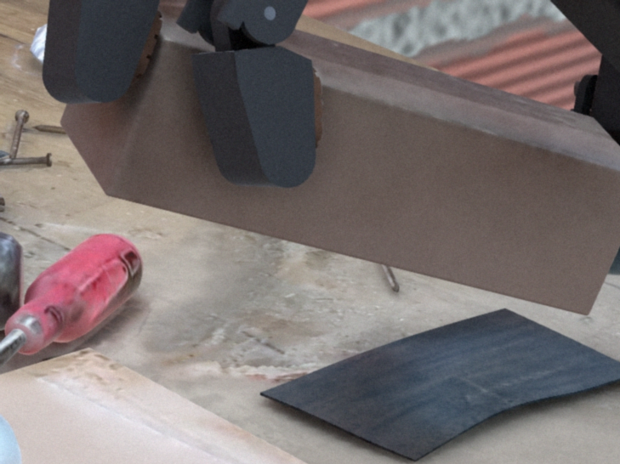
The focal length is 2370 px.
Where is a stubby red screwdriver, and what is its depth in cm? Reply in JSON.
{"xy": [75, 283], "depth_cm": 79.3}
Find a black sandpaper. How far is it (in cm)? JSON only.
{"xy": [441, 374], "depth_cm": 79.1}
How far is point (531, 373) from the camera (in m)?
0.797
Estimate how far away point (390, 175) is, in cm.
47.9
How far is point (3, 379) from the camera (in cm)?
73.2
